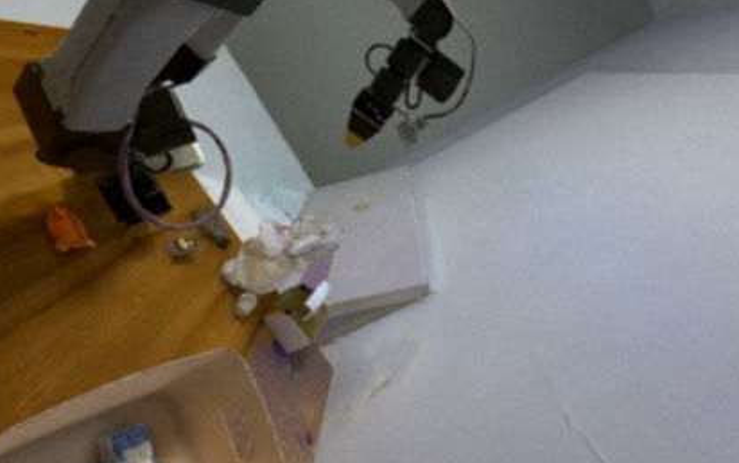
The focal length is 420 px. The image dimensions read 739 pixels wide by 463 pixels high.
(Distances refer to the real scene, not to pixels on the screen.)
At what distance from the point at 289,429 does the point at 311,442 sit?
0.210ft

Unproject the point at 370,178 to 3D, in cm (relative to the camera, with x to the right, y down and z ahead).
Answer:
(0.6, -26.6, 208.9)

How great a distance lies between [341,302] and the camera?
1.052 meters

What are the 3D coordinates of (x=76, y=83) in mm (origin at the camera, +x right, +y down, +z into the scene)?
(-230, -116, 335)

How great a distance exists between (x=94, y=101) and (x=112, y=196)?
0.741 feet

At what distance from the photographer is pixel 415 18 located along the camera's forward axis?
660 mm

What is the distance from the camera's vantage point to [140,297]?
1.884ft

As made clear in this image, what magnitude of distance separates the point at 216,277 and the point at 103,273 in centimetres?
21.2

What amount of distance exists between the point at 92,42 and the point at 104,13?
26mm

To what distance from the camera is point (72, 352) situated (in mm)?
460

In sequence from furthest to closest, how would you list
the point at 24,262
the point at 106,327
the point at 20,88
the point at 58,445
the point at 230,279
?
the point at 230,279 → the point at 106,327 → the point at 24,262 → the point at 58,445 → the point at 20,88

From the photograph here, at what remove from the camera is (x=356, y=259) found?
49.60 inches

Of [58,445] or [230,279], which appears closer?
[58,445]

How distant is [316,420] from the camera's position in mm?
810

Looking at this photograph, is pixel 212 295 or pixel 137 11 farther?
pixel 212 295

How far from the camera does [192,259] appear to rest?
70.5 cm

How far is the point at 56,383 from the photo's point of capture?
43.3 cm
